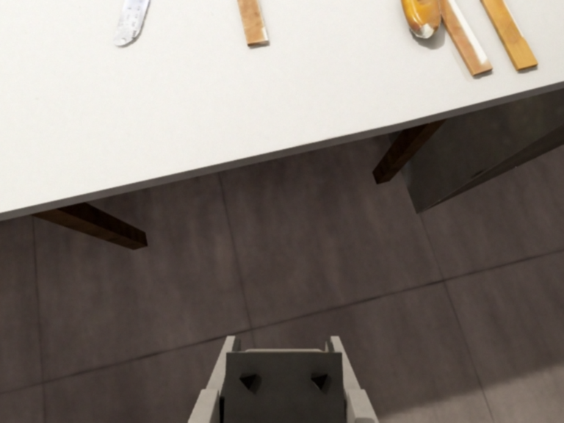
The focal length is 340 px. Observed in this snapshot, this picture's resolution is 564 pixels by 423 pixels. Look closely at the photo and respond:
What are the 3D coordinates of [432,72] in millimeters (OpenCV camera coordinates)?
(150, -139, 338)

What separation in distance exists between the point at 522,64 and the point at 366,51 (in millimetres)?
153

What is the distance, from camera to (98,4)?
35.6 cm

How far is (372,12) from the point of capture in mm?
356

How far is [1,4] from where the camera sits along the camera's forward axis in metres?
0.355

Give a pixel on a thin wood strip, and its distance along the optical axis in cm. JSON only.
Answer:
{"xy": [497, 7], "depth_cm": 35.2}

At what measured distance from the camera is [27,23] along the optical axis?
0.349 m

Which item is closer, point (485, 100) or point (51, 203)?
point (51, 203)

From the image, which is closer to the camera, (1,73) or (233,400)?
(233,400)

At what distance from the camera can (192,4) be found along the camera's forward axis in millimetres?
357

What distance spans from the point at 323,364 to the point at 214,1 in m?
0.387

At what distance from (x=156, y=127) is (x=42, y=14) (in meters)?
0.183

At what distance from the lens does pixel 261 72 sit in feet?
1.104

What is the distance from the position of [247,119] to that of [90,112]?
0.149m

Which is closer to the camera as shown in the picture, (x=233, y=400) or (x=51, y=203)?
(x=233, y=400)

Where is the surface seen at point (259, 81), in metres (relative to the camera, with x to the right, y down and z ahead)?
(-0.022, -0.128, 0.334)

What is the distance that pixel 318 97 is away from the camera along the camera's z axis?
33.0cm

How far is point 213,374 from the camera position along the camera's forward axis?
0.147 meters
